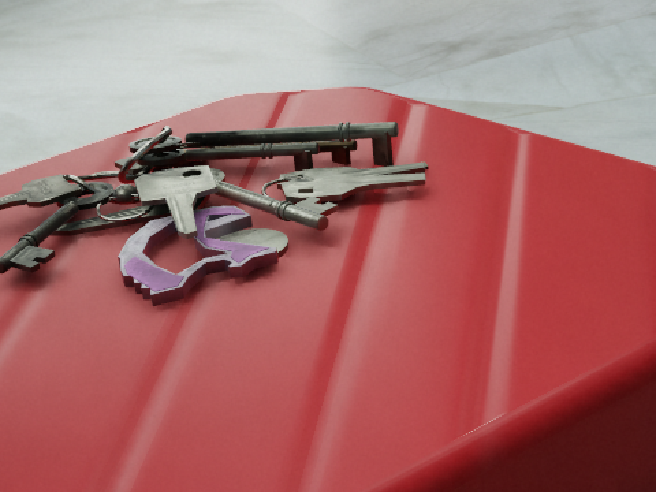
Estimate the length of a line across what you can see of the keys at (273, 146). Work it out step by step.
Real size ~ 8.9 cm
Opposite edges: (131, 156), (390, 138)
Size in pixels = sqrt((390 - 131)**2 + (156 - 138)**2) = 260 px
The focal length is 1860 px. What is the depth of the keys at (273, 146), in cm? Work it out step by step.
Distance = focal length * real size / size in pixels = 1860 * 8.9 / 260 = 63.7 cm
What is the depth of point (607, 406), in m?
0.488
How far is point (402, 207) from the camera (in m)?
0.609
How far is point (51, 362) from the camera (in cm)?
52.3
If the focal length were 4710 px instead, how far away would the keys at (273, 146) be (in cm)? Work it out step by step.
Distance = focal length * real size / size in pixels = 4710 * 8.9 / 260 = 161.2 cm
